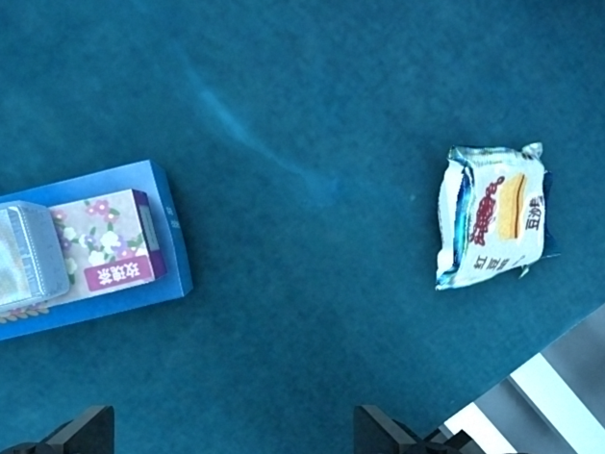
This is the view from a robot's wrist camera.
Between the spot at pixel [551, 271] and the spot at pixel [50, 158], the one more in the foreground is the spot at pixel [50, 158].
Comparing how far the spot at pixel [89, 257] and the white snack packet near [504, 195] are from the camera, the nearer is the spot at pixel [89, 257].
The distance from the camera to the spot at pixel [466, 437] comes out to 13.5 in.
Measured point to point, the white snack packet near [504, 195] and the spot at pixel [401, 46] are 5.5 in apart.
The depth of the spot at pixel [427, 239] is 13.8 in.
From the lens, the spot at pixel [540, 223] is about 13.1 in away.
The spot at pixel [551, 271] and the spot at pixel [427, 239] sit about 4.2 in from each other.
The spot at pixel [401, 46] appears at a camera distance of 13.8 in.
